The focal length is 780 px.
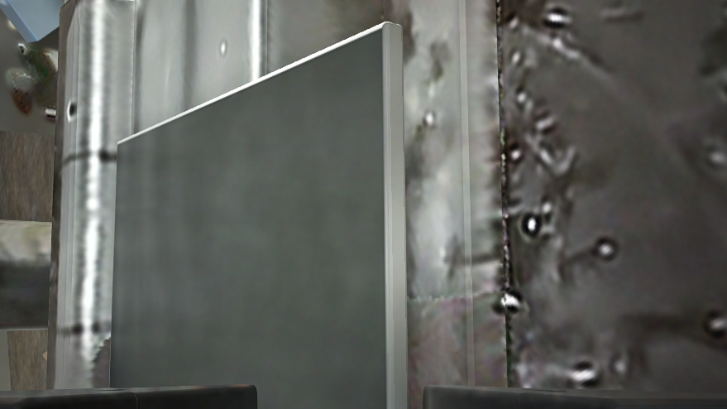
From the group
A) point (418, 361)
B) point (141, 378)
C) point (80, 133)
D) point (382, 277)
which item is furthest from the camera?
point (80, 133)

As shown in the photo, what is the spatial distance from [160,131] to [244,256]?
0.057 m

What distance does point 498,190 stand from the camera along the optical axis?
176 mm

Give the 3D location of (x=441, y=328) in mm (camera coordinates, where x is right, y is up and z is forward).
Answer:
(17, -27, 174)

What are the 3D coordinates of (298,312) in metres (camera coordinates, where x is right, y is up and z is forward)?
(-0.012, -0.020, 0.145)

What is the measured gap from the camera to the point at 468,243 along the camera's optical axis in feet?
0.556

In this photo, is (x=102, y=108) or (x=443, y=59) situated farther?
(x=102, y=108)

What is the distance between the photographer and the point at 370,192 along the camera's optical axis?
131 mm

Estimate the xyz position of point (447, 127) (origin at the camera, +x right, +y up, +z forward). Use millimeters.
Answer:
(19, 17, 176)

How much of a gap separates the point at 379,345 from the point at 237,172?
2.32 inches

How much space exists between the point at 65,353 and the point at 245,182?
90 millimetres

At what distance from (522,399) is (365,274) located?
0.191 ft

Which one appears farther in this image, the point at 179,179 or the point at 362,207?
the point at 179,179

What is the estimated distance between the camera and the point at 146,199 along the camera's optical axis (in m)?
0.207

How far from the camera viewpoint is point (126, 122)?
0.234 metres

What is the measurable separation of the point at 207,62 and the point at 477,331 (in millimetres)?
94

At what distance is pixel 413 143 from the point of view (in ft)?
0.609

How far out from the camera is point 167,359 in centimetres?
19.0

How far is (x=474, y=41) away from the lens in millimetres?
177

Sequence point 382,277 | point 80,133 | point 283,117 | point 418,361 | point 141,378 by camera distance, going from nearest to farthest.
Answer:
point 382,277, point 283,117, point 418,361, point 141,378, point 80,133

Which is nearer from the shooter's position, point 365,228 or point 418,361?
point 365,228

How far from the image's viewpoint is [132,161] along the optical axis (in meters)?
0.217

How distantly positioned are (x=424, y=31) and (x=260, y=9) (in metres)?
0.039
